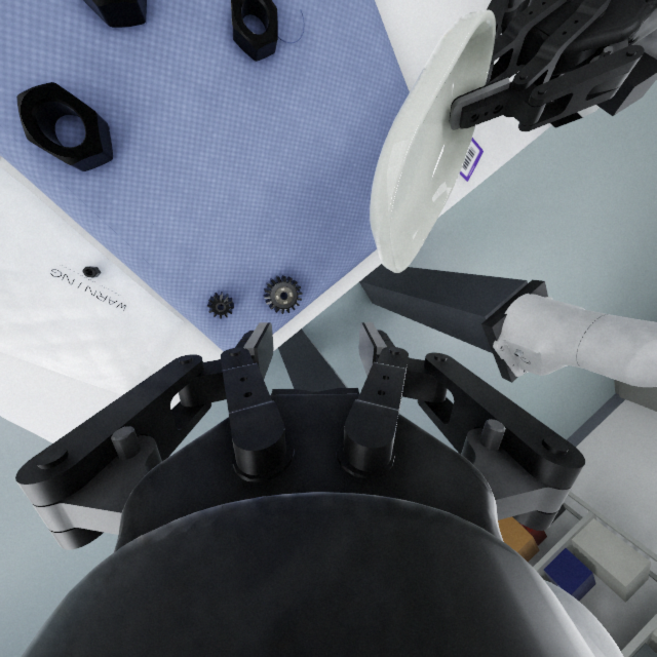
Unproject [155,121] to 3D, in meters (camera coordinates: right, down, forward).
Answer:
(-0.182, -0.218, 0.260)

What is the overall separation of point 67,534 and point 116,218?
0.323 metres

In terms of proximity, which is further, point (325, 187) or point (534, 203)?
point (534, 203)

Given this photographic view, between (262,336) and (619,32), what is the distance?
0.302m

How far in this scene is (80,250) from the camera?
291 millimetres

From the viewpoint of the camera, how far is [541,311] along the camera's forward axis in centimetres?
52.2

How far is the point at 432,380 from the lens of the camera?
0.106m

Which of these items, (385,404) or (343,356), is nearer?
(385,404)

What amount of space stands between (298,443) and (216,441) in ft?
0.072

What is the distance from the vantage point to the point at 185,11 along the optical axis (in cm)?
24.4

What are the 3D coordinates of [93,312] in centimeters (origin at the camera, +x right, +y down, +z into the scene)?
(-29.7, -2.0, 31.3)

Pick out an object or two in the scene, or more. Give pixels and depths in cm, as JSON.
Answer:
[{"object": "white plate", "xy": [426, 134], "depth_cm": 19.4}, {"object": "small black nut", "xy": [247, 40], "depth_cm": 24.9}]

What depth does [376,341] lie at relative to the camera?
0.125m

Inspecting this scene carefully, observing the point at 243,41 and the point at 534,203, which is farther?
the point at 534,203

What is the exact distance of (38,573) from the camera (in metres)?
1.110

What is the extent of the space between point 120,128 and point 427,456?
0.387 m

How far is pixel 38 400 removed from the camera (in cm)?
32.3

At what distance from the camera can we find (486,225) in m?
1.351
